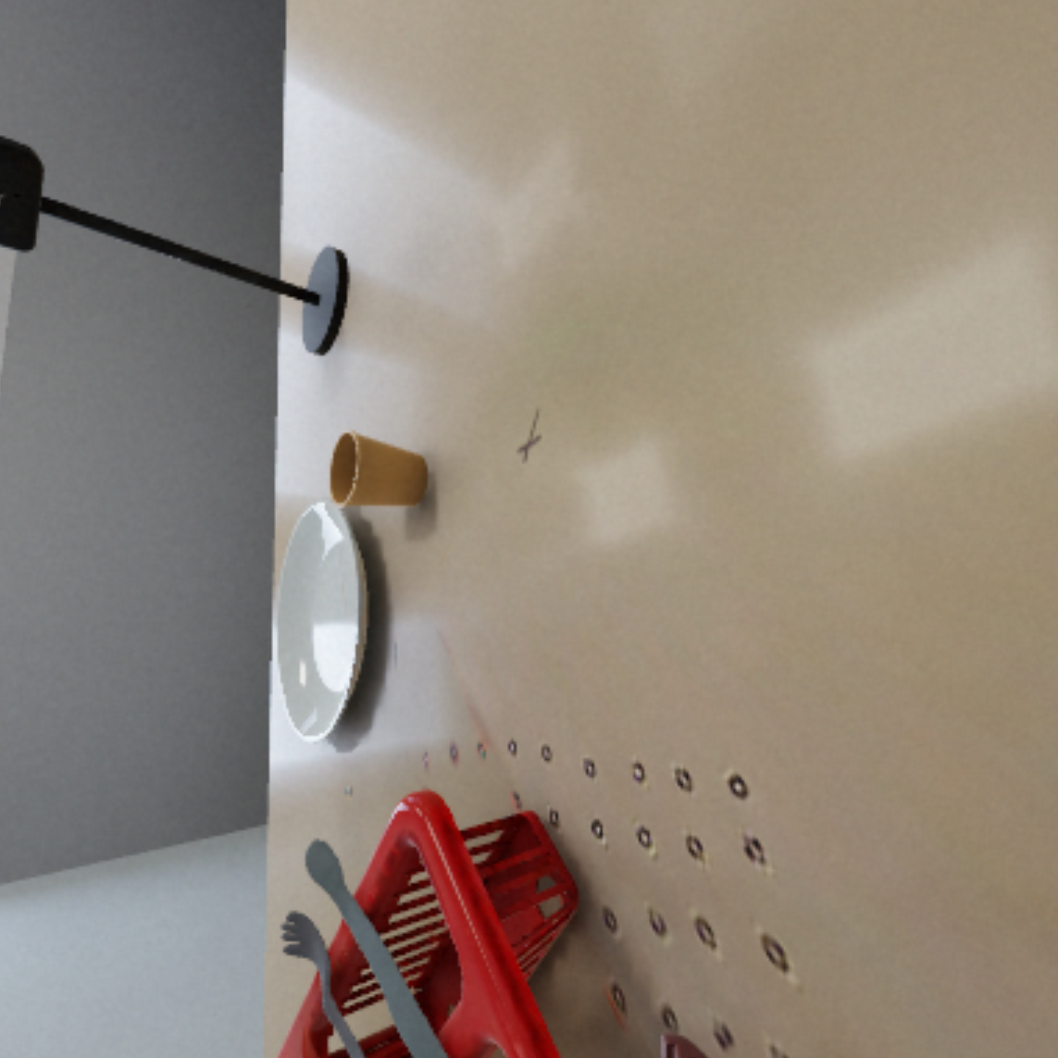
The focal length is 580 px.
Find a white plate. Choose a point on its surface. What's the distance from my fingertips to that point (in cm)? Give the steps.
Where the fingertips would meet: pixel (608, 1037), depth ≈ 14.9 cm
White plate: pixel (323, 556), depth ≈ 51.5 cm
Ahead = object depth - fingertip depth = 51.5 - 14.9 = 36.6 cm
Right of the fingertips ≈ -23.9 cm
Down from the fingertips ≈ -12.2 cm
Total distance = √(ahead² + right² + down²) = √(36.6² + (-23.9)² + (-12.2)²) = 45.4 cm
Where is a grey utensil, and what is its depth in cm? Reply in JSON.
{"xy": [329, 862], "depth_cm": 28.3}
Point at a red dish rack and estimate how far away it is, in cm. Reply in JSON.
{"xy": [504, 1006], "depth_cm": 18.6}
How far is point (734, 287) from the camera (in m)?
0.218
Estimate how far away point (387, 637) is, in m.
0.418
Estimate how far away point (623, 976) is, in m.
0.235
